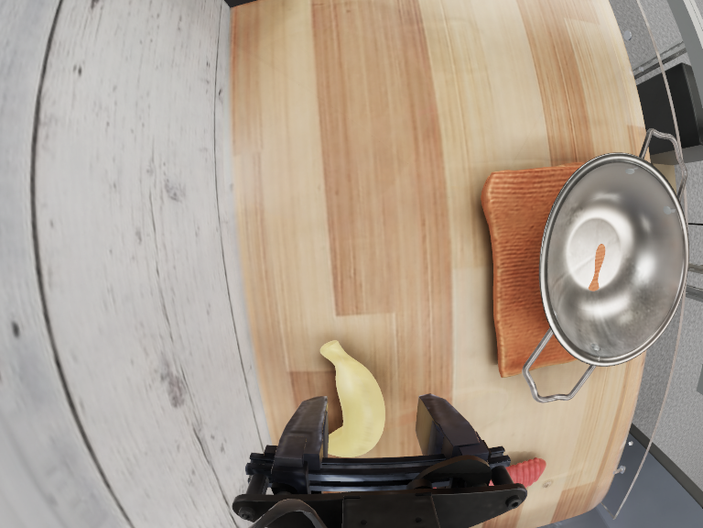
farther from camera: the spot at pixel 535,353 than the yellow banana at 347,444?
no
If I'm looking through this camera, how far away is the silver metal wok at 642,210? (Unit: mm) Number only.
127
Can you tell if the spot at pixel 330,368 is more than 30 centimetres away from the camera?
no
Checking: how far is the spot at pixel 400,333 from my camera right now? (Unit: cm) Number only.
16.9
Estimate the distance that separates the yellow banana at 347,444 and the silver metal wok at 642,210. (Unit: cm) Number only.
19.9
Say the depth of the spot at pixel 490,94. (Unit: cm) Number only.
14.8
